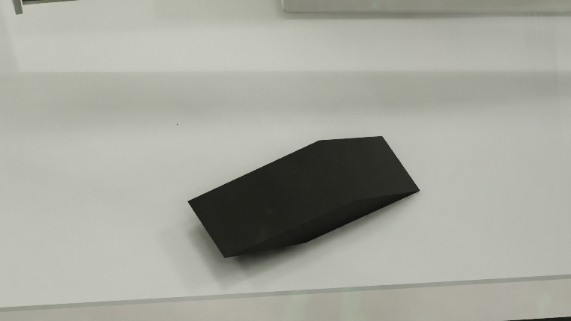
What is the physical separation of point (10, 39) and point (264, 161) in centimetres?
15.8

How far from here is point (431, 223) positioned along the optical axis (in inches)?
18.91

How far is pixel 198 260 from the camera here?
1.487 ft

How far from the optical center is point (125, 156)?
1.681 feet

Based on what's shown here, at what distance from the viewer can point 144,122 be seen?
53.7 cm

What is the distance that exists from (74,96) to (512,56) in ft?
0.67

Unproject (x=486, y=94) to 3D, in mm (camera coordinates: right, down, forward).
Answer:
(89, -29, 571)

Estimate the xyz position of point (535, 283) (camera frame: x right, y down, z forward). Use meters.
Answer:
(0.088, 0.043, 0.456)

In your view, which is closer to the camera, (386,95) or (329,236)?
(329,236)

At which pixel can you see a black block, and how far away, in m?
(357, 180), 0.486 m

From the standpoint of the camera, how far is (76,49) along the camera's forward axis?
0.59m

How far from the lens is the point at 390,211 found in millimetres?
486

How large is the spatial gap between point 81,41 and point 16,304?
0.20 m

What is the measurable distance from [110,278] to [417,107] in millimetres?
177

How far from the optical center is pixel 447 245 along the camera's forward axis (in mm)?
468

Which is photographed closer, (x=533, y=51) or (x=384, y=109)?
(x=384, y=109)

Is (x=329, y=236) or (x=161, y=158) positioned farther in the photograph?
(x=161, y=158)

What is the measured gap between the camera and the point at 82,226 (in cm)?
46.9
